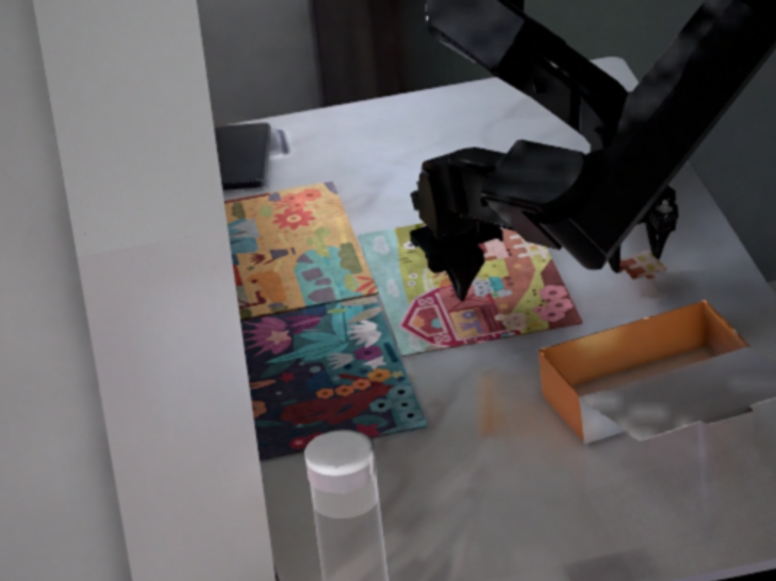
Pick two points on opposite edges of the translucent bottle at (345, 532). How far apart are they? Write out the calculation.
Real size: about 6.9 cm
Opposite edges: (317, 536), (382, 529)
Size in pixels = sqrt((382 - 317)^2 + (536 - 529)^2) = 65 px
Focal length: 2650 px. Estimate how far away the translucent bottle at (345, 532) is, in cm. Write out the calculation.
Depth = focal length * real size / size in pixels = 2650 * 6.9 / 65 = 281.3 cm
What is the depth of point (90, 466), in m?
2.75
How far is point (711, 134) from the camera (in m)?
4.54
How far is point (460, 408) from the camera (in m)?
3.18
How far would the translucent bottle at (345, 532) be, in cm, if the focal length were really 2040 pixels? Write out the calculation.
Depth = focal length * real size / size in pixels = 2040 * 6.9 / 65 = 216.6 cm
